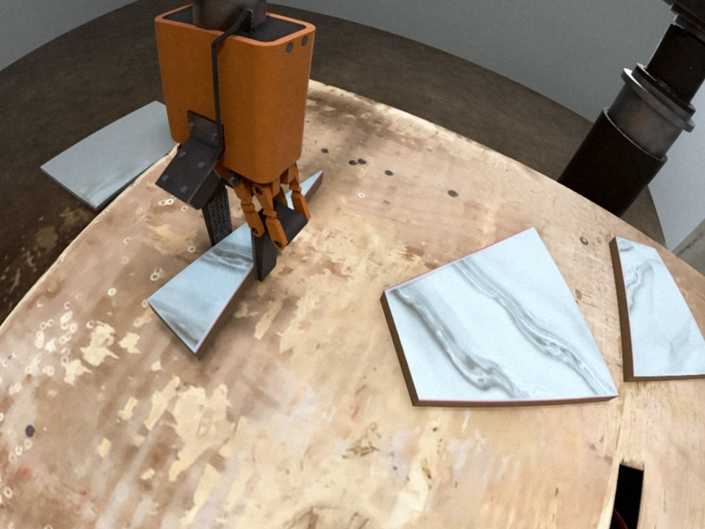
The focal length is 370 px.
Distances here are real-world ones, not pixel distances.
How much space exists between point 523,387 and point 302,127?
0.265 meters

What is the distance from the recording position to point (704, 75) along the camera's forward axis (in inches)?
13.97

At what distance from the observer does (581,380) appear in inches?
11.58

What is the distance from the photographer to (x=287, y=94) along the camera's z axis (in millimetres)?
163

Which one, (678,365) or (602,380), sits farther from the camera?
(678,365)

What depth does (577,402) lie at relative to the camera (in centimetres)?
29.3

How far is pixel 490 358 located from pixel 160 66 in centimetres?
31.8

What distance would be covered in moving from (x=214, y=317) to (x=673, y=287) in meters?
0.585

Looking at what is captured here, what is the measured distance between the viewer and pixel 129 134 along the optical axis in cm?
168.6

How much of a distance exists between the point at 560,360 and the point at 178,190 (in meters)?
0.337

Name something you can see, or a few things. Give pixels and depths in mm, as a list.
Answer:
- tapered marble offcut (198, 322): 254 mm

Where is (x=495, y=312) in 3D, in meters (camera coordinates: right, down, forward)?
(0.130, 0.044, 0.323)

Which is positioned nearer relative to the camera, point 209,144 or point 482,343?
point 209,144

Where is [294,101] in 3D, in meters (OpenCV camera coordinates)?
(-0.029, -0.081, 0.172)

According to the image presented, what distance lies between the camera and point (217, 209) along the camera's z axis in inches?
10.68

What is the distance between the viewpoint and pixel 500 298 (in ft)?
1.096

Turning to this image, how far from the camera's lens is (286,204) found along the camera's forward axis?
10.01 inches

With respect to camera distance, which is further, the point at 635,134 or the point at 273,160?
the point at 635,134
